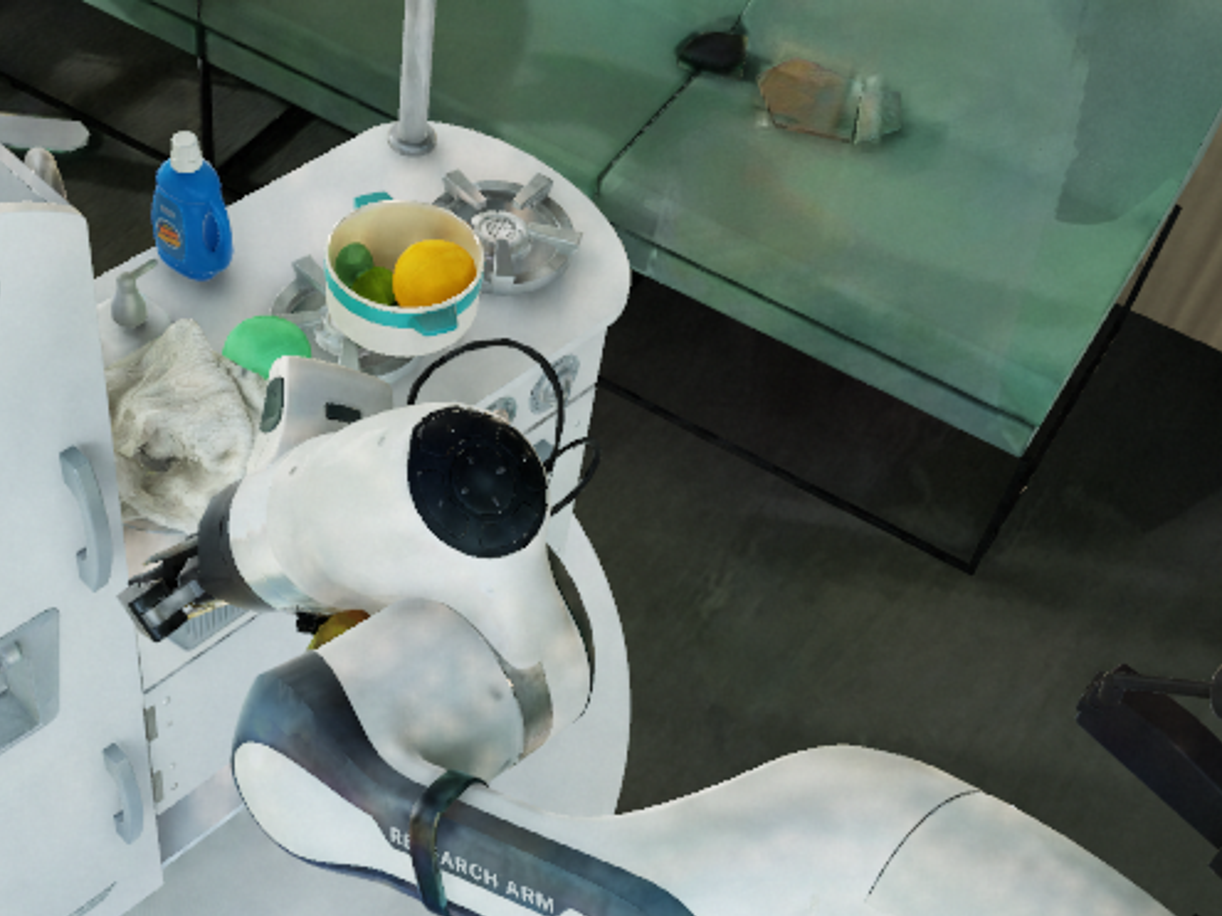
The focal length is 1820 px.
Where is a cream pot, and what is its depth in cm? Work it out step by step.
Pixel: (408, 223)
Opposite edges: (323, 260), (478, 291)
Span in the image = √((478 − 323)² + (291 − 260)²) = 158 px
Actual span ≈ 12.8 cm
Distance from the camera = focal length × actual span ÷ span in the image = 1820 × 12.8 ÷ 158 = 147.4 cm
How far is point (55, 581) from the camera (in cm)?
117.8
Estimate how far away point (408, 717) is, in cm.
79.5
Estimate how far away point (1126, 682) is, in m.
1.082
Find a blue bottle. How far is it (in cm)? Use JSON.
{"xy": [201, 233], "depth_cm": 145.4}
